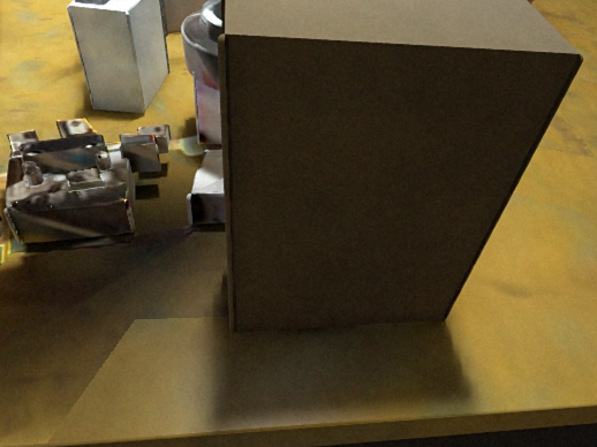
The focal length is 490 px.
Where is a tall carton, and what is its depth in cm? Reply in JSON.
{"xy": [379, 81], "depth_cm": 14.6}
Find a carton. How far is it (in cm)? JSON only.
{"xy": [128, 66], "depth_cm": 31.9}
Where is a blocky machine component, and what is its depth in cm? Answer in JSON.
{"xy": [57, 174], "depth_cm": 25.8}
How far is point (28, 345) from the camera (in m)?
0.218
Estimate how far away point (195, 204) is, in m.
0.268
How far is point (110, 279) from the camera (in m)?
0.247
